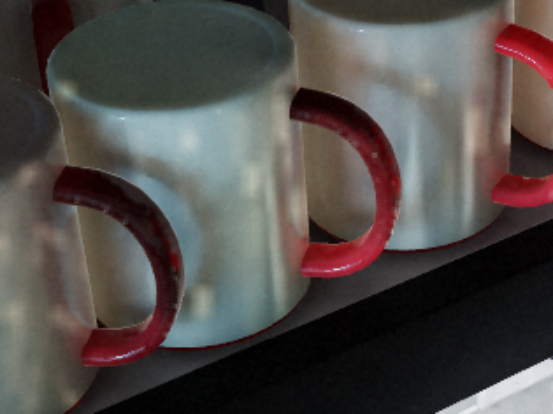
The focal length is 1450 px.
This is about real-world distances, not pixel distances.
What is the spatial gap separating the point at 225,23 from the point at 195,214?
0.07 meters

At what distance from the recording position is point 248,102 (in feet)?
1.50

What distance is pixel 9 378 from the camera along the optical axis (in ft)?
1.50

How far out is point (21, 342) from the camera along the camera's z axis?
1.484 ft

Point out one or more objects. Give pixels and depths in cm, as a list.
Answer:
- mug (373, 48): 49.3 cm

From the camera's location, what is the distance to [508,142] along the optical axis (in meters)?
0.54

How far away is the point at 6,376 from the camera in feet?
1.49

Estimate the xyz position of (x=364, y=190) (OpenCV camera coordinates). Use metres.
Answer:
(0.032, -0.006, 0.528)

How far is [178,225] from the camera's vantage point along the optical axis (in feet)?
1.55

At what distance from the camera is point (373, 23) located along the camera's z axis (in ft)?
1.61

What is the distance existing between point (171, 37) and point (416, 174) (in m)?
0.10

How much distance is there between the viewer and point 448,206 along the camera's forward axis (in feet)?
1.74

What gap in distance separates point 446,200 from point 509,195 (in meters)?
0.03

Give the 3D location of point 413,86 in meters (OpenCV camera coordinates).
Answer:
(0.047, -0.042, 0.499)
